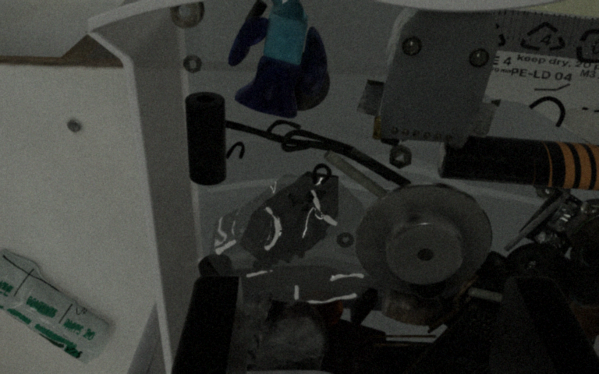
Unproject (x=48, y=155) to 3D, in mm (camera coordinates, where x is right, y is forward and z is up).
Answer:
(-138, 339, 17)

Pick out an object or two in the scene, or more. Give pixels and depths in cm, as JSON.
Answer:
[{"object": "black spacer", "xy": [212, 120], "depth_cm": 18.4}, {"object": "black looped cord", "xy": [328, 146], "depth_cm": 19.3}, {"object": "gray flat component", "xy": [443, 102], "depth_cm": 17.2}, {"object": "metal pulley", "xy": [390, 242], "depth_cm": 19.5}]

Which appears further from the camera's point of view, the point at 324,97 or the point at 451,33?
the point at 324,97

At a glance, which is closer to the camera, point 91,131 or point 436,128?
point 436,128

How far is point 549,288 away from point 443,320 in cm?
12.5

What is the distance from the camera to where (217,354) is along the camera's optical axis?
0.081m

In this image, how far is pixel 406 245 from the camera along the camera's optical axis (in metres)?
0.195

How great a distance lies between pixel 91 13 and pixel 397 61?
511 mm

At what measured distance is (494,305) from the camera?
226 millimetres

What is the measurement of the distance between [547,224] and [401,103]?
0.070m

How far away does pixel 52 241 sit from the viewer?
1.213 ft

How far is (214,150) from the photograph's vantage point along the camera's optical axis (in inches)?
7.47

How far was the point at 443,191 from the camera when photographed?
0.628 feet

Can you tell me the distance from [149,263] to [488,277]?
8.72 inches

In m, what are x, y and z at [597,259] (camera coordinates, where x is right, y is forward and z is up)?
(0.096, 0.198, -0.023)

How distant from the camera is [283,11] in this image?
166mm

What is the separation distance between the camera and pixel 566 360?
0.263ft

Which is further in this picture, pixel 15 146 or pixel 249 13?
pixel 15 146
